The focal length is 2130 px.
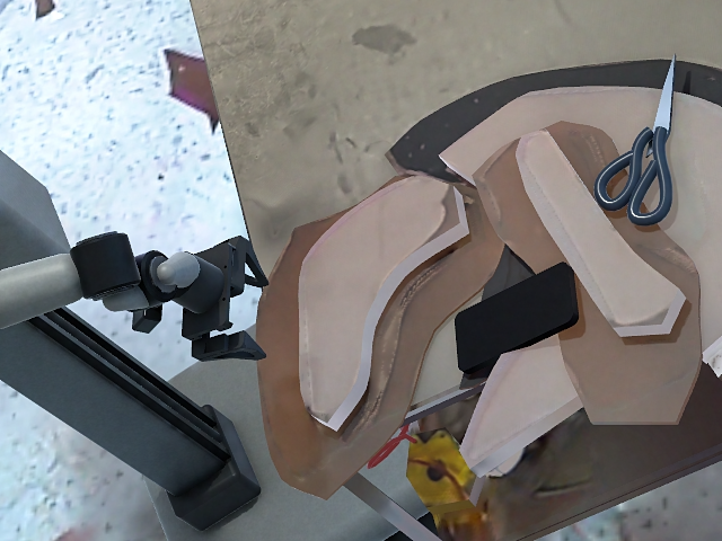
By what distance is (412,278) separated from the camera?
2540 mm

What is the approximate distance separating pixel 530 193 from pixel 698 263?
0.717 ft

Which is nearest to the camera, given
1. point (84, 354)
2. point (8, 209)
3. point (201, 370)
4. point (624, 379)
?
point (624, 379)

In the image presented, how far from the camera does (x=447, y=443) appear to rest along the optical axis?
9.538 ft

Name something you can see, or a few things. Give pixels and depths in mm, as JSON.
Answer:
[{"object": "pale curved cutout", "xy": [335, 381], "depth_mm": 2494}, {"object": "blue scissors", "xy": [636, 187], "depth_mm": 2404}, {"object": "black phone", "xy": [480, 324], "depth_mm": 2453}, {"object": "pale pink strip", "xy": [557, 205], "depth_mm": 2428}]

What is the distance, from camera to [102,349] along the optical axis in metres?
3.15

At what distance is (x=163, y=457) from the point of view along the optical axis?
3337 mm

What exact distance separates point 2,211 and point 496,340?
0.70m

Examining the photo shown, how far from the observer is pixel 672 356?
2312mm

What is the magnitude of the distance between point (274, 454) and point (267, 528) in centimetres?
94.6

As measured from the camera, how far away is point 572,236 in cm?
240.4

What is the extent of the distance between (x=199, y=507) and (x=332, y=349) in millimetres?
987

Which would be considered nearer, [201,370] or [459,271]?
[459,271]

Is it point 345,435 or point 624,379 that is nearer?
point 624,379

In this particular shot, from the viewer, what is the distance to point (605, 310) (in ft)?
7.69

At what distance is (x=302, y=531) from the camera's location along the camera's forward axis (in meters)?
3.41

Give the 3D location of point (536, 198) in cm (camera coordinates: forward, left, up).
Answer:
(244.4, -20.1, 8.2)

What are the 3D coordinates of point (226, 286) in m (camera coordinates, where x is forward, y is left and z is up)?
(2.357, 0.149, -0.018)
